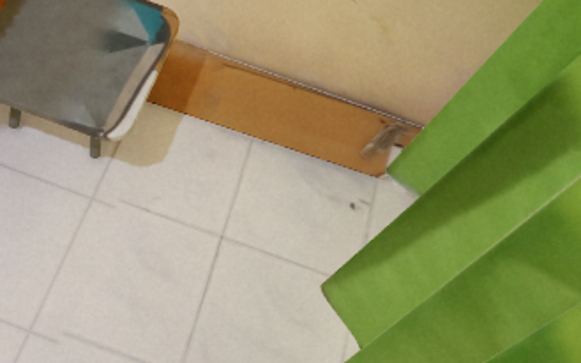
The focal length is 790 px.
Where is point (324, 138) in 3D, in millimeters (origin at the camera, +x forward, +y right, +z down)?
(1918, 75, -109)

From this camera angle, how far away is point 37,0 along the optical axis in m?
1.681

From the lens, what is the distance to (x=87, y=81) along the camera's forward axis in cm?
161.4

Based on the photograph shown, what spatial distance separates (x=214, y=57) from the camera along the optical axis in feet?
6.410

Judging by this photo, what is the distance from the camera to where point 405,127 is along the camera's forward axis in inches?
78.34

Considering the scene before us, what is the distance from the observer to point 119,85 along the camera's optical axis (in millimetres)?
1629

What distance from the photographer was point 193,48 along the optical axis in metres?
1.951

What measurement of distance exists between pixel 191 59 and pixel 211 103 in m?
0.137

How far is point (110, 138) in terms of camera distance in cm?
157.5

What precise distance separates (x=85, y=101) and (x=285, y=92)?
552mm

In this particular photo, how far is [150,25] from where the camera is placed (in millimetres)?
1723

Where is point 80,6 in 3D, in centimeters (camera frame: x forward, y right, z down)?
(170.2, -47.6, -39.8)

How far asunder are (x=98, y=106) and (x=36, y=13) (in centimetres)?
28.2

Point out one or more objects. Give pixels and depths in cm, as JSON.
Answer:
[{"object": "orange board", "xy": [209, 83], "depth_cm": 191.3}, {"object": "stool", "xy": [52, 37], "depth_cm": 164.4}]

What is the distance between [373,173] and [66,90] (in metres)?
0.750
